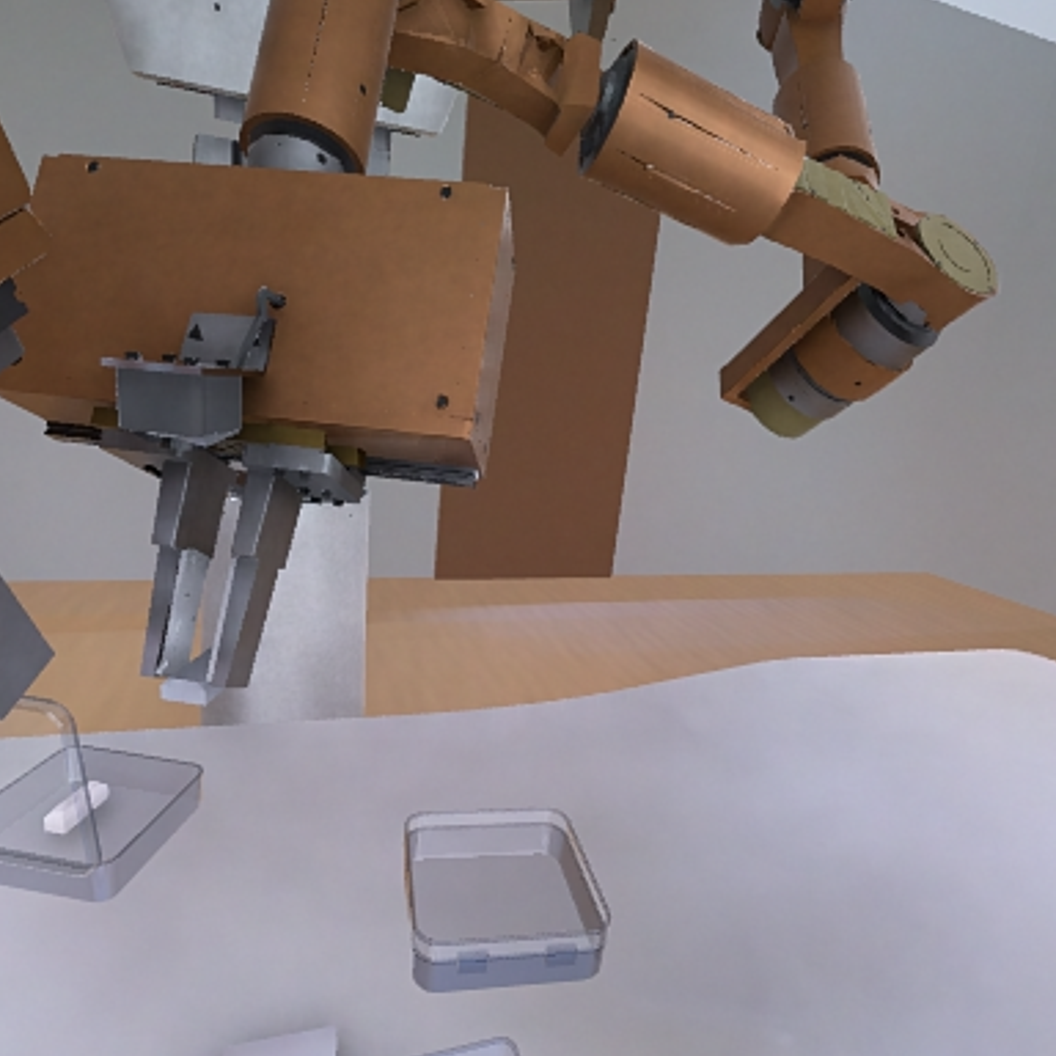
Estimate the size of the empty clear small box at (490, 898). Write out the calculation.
Actual span ~ 5.6 cm
Opposite edges: (407, 904), (601, 891)
Apparent span = sqrt((601 - 407)**2 + (904 - 891)**2) = 194 px
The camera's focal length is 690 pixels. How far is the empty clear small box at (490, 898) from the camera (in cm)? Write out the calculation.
Distance = focal length * actual span / apparent span = 690 * 5.6 / 194 = 19.9 cm
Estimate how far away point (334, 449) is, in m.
0.222
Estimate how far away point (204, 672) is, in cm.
21.6
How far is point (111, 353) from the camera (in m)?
0.214
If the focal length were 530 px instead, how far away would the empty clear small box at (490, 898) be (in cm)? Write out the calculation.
Distance = focal length * actual span / apparent span = 530 * 5.6 / 194 = 15.3 cm
